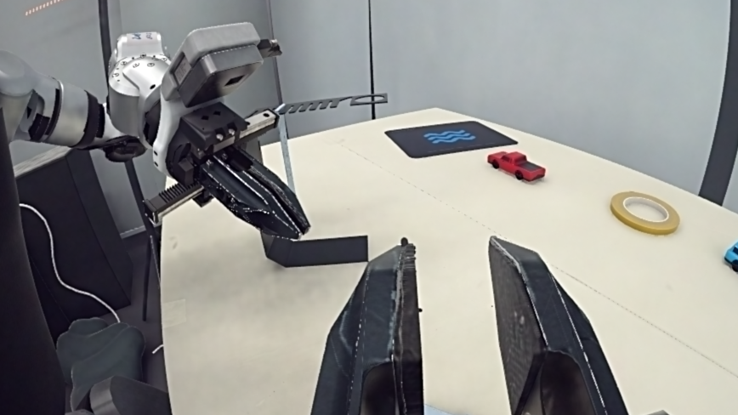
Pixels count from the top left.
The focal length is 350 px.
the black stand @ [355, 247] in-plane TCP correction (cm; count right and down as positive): -7.8, 17.7
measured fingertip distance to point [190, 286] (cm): 36.9
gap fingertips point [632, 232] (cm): 42.4
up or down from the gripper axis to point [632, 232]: down
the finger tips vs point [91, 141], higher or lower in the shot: lower
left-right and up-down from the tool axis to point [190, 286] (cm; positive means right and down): -26.9, 18.7
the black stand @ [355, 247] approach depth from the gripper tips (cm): 24.8
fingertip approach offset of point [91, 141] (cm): 17.4
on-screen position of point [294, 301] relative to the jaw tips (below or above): below
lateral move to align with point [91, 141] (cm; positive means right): -36.3
